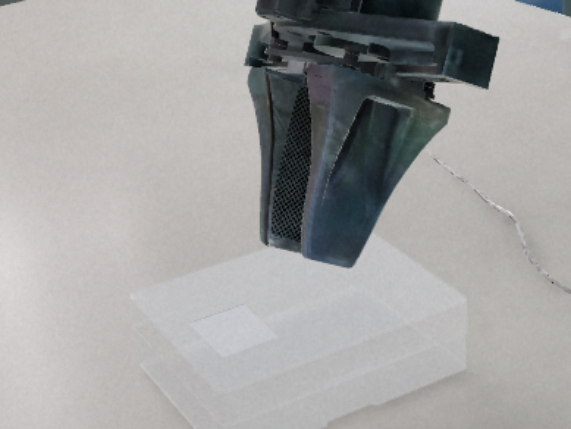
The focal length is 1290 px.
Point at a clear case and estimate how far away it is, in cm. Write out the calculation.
Position in the image: (285, 372)
Endpoints: (157, 386), (451, 288)
Span in pixels = √((451 - 157)² + (386 - 288)²) = 310 px
True span ≈ 12.2 cm
Distance = focal length × true span / span in pixels = 1290 × 12.2 / 310 = 50.8 cm
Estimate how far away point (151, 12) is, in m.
1.00
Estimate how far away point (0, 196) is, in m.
0.70
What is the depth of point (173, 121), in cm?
78.9
